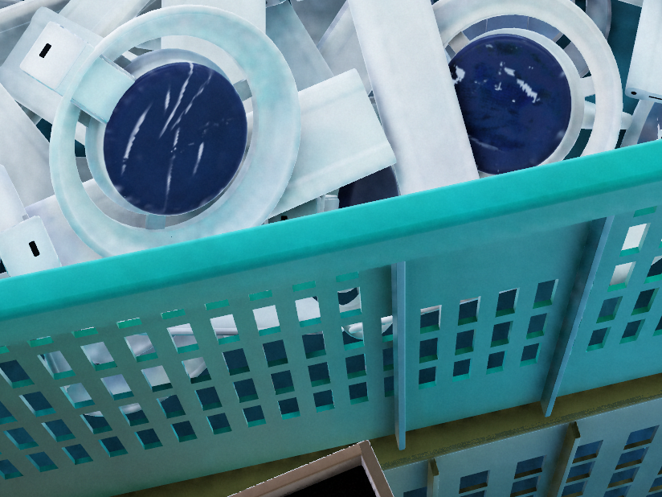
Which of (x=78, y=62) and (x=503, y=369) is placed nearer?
(x=78, y=62)

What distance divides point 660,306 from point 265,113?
0.768 feet

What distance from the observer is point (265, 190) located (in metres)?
0.94

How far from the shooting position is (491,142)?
1006 mm

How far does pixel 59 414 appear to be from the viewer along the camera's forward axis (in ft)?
3.06

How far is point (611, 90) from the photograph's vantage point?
986 millimetres

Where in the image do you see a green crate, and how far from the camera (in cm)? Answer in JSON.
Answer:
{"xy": [457, 355], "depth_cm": 99.1}

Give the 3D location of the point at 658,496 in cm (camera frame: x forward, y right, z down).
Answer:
(152.3, 26.4, 20.0)

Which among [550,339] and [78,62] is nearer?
[78,62]

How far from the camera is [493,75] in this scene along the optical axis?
1.00m

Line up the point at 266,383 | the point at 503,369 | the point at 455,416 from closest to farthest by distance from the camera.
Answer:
the point at 266,383
the point at 503,369
the point at 455,416

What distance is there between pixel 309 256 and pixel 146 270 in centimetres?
6.4

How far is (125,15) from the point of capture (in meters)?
1.03

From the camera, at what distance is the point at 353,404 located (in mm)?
1042

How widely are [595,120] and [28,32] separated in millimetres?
319

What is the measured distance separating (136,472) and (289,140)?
24.7 cm

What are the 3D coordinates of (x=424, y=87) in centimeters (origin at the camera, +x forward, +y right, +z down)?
(99.3, 4.9, -8.5)

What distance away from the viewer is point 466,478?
153.3cm
